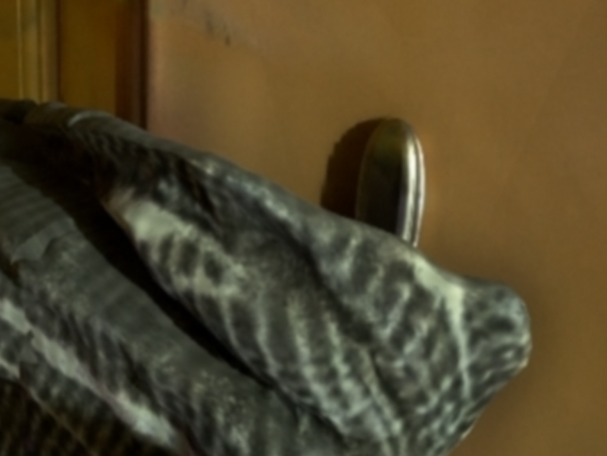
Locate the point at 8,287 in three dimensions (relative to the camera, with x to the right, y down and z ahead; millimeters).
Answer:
(-50, 10, 137)

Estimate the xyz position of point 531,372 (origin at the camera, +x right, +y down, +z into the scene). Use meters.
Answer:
(0.033, 0.021, 0.132)

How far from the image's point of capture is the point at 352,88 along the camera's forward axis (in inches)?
5.45

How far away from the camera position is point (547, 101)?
0.12m

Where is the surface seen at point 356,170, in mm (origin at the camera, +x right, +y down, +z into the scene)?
(9, -10, 142)

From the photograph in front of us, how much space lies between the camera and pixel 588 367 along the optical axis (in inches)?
4.98

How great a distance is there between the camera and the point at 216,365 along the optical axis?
0.12 meters

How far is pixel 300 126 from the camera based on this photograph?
14.6 cm

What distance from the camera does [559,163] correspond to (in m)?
0.12

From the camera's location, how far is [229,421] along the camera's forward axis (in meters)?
0.11

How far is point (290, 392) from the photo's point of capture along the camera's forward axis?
0.11 m

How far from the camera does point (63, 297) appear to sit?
126 mm
